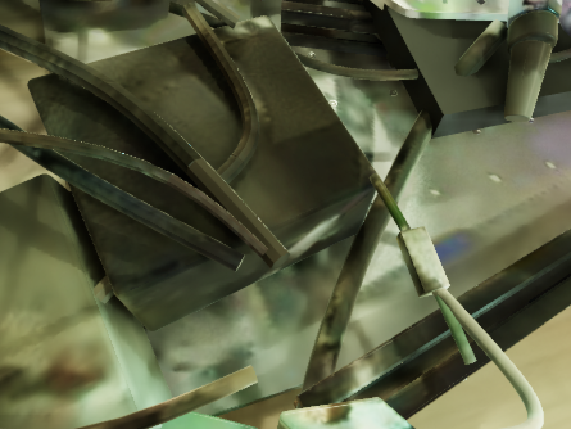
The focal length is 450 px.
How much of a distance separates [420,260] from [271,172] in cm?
6.9

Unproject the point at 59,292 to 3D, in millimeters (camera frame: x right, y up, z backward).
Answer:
(-77, -29, -169)

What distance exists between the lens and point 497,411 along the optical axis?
198mm

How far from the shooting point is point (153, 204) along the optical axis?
0.578 feet

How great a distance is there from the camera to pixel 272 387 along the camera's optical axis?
0.19m

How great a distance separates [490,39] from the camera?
0.750 feet

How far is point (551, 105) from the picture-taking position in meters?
0.24

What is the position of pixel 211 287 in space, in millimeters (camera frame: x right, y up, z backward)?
(-28, -32, -191)

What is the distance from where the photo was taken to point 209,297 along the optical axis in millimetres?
200

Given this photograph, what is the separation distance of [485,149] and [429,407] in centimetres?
15.4

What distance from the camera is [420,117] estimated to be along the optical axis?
0.23 meters

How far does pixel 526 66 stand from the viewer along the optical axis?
0.21m

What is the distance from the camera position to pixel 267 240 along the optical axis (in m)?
0.16

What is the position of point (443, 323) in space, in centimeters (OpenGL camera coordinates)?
(6.9, -4.7, -18.0)
